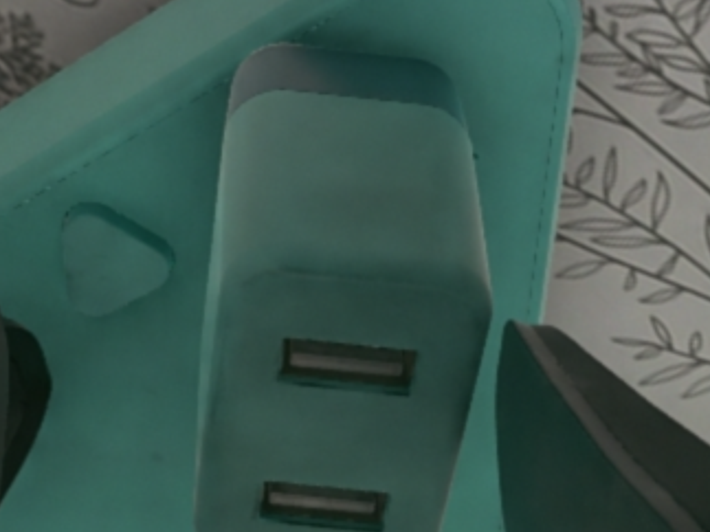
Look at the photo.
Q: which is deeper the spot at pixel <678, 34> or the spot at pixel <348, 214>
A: The spot at pixel <678, 34>.
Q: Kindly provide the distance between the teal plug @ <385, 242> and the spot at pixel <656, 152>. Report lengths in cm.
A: 8.5 centimeters.
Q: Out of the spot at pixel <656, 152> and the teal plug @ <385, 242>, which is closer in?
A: The teal plug @ <385, 242>.
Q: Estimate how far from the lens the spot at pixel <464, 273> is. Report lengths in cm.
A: 13.6 centimeters.
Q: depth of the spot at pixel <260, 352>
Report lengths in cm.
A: 13.8 centimeters.
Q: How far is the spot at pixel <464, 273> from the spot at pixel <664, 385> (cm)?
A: 10.5 centimeters.
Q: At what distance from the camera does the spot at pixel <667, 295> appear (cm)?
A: 22.4 centimeters.
